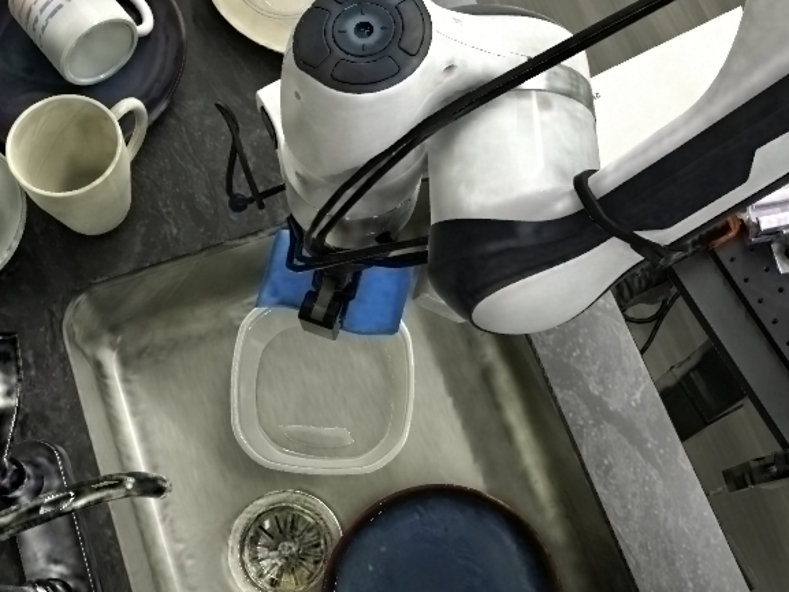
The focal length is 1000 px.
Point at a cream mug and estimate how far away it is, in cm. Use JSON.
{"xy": [60, 136], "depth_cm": 86.5}
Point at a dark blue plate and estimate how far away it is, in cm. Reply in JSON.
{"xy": [436, 562], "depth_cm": 93.7}
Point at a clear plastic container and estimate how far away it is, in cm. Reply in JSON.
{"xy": [256, 446], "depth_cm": 94.8}
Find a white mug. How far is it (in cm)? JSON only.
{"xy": [93, 44], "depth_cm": 90.0}
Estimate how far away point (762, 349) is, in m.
1.008
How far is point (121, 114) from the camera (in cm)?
82.9
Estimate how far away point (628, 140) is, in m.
1.062
